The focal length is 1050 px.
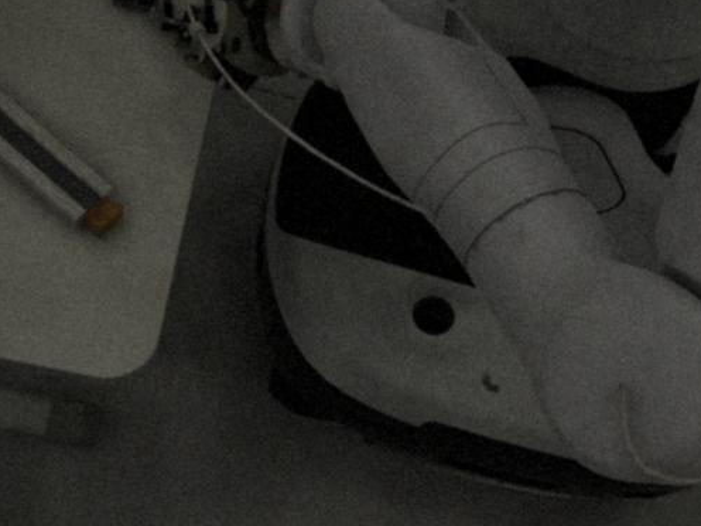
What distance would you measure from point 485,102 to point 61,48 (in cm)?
47.7

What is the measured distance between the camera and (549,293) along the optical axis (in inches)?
21.95

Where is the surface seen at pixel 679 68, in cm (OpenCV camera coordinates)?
(28.4, -16.8, 90.9)

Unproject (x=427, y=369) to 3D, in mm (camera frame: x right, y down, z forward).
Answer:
(89, 123, 1213)

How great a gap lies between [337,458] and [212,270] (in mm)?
329

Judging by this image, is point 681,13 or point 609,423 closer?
point 609,423

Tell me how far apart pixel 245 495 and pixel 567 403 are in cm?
97.8

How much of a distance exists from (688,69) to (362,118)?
394mm

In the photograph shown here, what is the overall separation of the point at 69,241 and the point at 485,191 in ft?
1.356

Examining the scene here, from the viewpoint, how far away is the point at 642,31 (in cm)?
86.4

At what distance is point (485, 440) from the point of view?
4.118ft

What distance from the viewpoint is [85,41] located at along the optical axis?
0.949 meters

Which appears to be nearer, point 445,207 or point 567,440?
point 567,440

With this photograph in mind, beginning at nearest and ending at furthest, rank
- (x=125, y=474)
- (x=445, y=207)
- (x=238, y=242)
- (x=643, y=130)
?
1. (x=445, y=207)
2. (x=643, y=130)
3. (x=125, y=474)
4. (x=238, y=242)

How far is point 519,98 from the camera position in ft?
2.113

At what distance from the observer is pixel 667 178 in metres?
1.067

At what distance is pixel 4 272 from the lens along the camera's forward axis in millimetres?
847

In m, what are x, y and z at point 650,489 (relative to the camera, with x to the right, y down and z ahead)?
(0.384, 0.290, 1.345)

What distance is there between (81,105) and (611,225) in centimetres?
55.8

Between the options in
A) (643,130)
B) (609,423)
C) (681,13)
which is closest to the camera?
(609,423)

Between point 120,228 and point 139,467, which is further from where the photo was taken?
point 139,467

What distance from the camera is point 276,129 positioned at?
1.678 meters

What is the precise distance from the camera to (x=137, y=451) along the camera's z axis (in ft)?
4.678
